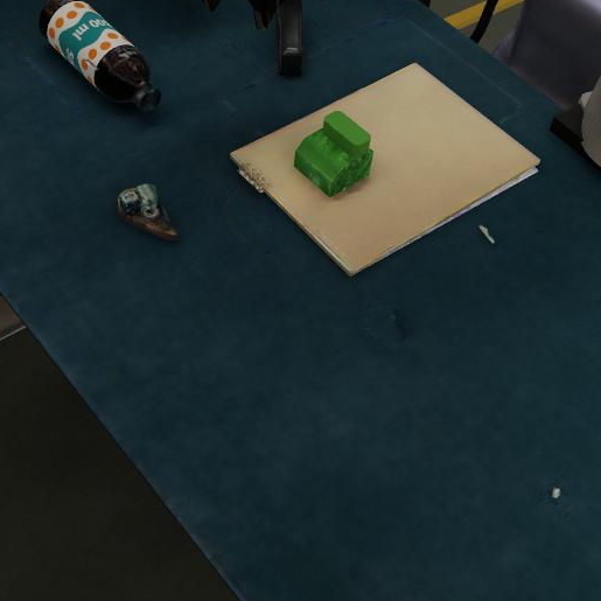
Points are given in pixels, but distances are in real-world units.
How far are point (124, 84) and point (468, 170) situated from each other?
40.5cm

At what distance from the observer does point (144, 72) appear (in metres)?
1.180

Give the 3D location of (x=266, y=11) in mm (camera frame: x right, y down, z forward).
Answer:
(-36, -311, 1107)

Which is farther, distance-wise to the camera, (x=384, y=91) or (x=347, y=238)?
(x=384, y=91)

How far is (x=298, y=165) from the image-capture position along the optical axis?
1.156 meters

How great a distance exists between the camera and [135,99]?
1.169 meters

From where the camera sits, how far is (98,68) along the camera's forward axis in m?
1.175

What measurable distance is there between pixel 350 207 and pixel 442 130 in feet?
0.582

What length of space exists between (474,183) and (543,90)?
16.58 inches

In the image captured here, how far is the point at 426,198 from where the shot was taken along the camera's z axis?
1152 millimetres

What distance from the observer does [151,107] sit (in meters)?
1.182

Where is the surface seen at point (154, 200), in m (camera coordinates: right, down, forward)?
(-0.154, -0.106, 1.088)

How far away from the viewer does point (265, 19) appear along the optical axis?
1.119m

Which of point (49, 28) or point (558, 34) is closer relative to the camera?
point (49, 28)

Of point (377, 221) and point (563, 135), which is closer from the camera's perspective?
point (377, 221)

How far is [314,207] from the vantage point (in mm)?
1128

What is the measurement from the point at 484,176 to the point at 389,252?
16.8 centimetres
